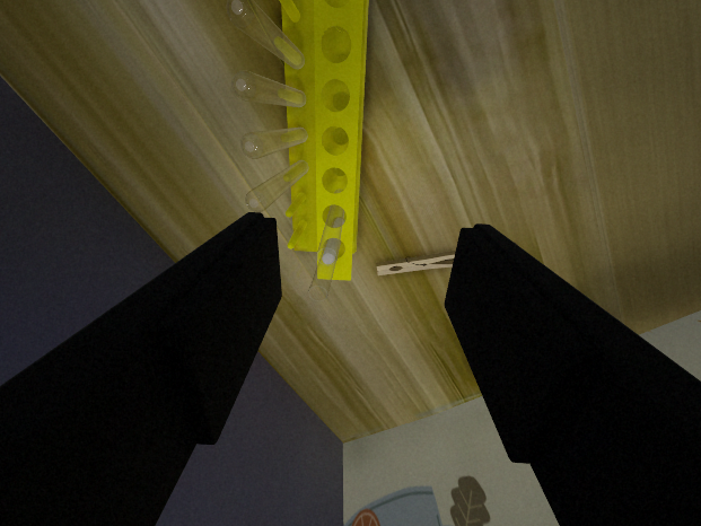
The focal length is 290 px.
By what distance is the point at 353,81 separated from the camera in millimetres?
221

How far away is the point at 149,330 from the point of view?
0.033 m

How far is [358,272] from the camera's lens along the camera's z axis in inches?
15.48

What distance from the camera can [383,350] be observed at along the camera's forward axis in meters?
0.451

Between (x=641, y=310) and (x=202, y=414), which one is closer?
(x=202, y=414)

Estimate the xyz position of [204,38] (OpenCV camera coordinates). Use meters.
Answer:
(-0.140, -0.216, 0.286)

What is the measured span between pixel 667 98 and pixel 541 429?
0.432m

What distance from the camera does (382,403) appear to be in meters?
0.503

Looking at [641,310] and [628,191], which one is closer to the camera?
[628,191]

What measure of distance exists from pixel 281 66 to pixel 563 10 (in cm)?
26.6

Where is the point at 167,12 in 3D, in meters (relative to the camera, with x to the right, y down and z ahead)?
(-0.171, -0.234, 0.279)

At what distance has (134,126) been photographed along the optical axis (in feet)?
1.060

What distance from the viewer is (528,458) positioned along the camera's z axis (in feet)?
0.137

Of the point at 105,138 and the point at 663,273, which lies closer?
the point at 105,138

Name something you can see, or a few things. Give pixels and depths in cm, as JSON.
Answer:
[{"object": "empty test tube", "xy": [294, 136], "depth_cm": 24.8}, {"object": "wooden test tube holder", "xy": [427, 260], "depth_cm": 36.8}]

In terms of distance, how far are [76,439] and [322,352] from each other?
451 mm

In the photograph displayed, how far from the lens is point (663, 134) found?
12.17 inches

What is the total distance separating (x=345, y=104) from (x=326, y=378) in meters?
0.396
